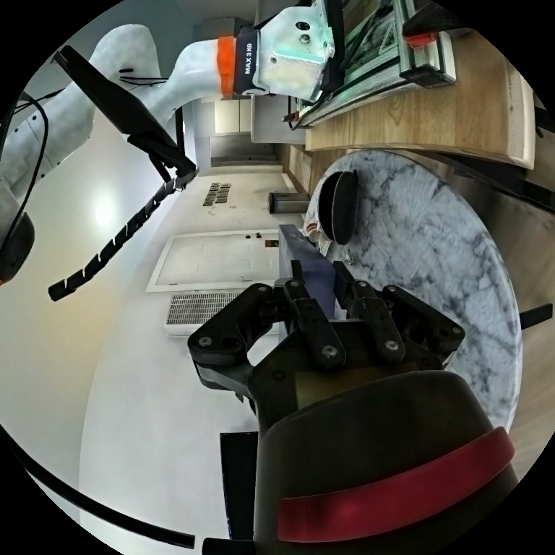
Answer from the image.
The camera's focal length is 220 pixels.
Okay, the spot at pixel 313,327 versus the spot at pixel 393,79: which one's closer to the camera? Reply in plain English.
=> The spot at pixel 313,327 is nearer the lens.
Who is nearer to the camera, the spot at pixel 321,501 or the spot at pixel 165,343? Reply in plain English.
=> The spot at pixel 321,501, by the look of it.
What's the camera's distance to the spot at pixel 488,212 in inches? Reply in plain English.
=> About 23.3 inches from the camera.
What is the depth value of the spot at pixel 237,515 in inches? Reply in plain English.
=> About 25.1 inches from the camera.
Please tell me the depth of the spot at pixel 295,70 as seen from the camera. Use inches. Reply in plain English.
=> I'd say 8.8 inches.
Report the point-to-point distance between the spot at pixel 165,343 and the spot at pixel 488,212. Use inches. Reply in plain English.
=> That's roughly 90.1 inches.
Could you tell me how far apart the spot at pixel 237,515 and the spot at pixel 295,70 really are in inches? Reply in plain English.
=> ~64.2 inches
